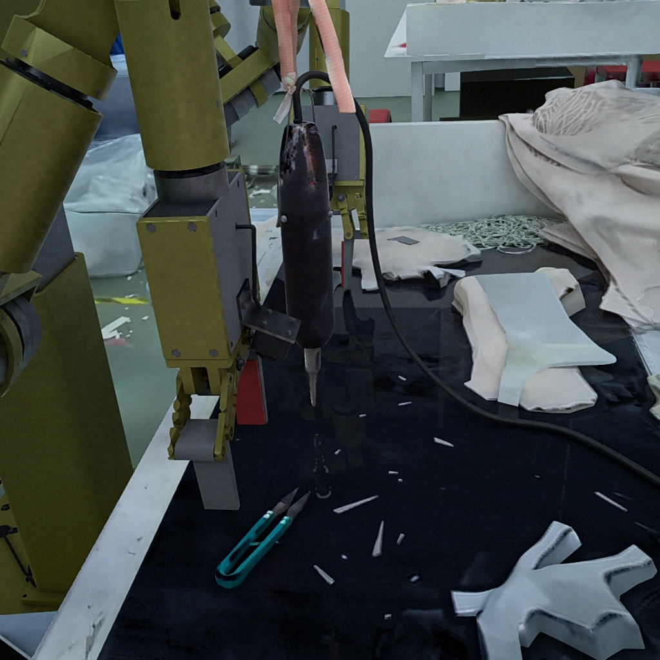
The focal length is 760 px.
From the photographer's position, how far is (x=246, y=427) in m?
0.69

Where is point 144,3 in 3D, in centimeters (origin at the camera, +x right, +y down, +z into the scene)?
(-9.2, -16.1, 37.5)

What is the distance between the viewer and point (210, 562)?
546 mm

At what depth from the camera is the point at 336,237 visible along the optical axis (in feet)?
3.52

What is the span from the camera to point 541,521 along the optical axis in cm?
56.4

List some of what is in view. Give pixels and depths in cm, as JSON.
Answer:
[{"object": "pale fabric cutout", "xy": [535, 337], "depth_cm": 76.9}, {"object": "white branching offcut", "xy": [575, 598], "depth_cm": 47.5}]

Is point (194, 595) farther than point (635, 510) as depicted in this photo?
No

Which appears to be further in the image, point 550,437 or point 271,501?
point 550,437

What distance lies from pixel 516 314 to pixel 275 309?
279 mm

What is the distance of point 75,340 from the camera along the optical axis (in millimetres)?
1012

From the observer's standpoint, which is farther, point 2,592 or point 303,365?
point 2,592

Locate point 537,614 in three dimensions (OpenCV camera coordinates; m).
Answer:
(0.130, 0.178, 0.474)

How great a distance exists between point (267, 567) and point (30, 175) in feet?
1.00

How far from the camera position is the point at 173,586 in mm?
528

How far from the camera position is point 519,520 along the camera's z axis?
1.858 feet

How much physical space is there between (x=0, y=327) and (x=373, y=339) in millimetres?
413

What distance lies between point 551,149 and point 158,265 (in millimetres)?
700

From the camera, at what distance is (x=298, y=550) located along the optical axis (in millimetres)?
552
